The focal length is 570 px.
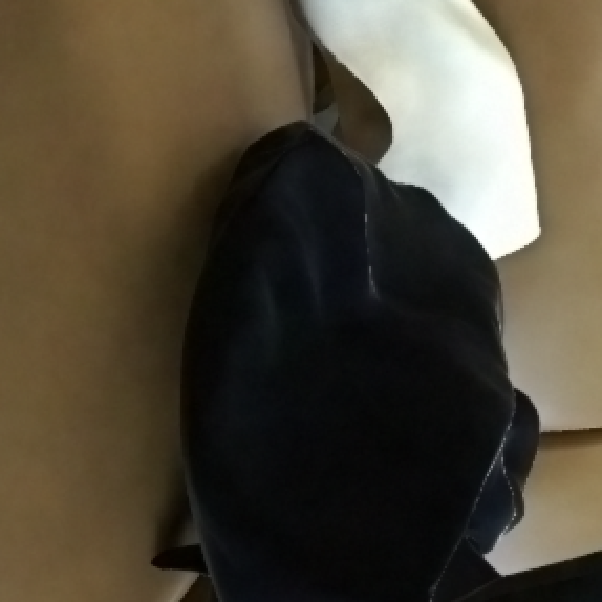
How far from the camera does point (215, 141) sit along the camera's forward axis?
22.8cm

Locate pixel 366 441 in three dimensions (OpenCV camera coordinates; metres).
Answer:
(0.018, 0.040, 0.159)

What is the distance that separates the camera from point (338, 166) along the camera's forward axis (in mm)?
186

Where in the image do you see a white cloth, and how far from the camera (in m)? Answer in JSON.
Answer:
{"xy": [441, 93], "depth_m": 0.358}

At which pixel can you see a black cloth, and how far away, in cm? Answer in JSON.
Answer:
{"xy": [374, 519], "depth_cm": 13.8}

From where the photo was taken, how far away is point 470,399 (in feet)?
0.565

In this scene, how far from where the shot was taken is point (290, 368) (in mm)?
172

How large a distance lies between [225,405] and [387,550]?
55 mm

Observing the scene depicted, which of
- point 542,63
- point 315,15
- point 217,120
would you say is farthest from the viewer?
point 542,63

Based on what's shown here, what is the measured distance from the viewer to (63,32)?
0.471ft

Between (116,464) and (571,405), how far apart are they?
0.426 meters

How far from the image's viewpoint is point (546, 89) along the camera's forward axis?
1.328 feet

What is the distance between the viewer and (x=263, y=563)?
5.19 inches

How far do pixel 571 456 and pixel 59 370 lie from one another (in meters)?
0.496

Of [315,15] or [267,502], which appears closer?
[267,502]

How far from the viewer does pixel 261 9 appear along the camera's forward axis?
27.0 centimetres

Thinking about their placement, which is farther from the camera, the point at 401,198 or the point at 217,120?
the point at 401,198

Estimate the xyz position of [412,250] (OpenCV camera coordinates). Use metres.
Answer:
(0.050, -0.022, 0.253)

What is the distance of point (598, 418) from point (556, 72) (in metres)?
0.320
